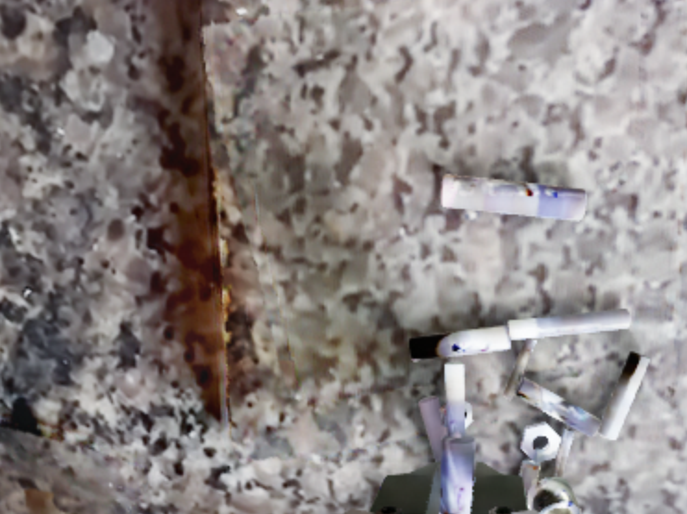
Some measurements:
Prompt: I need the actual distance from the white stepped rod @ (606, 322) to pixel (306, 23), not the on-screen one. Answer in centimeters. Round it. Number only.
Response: 13

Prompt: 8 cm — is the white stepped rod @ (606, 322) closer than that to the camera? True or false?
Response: False.

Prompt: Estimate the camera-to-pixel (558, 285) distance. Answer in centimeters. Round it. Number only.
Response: 17

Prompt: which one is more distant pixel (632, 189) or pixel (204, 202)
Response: pixel (204, 202)

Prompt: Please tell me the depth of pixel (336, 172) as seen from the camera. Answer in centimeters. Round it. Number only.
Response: 19

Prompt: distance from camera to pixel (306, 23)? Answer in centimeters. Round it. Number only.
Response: 19

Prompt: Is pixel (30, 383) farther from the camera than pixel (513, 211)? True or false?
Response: True.

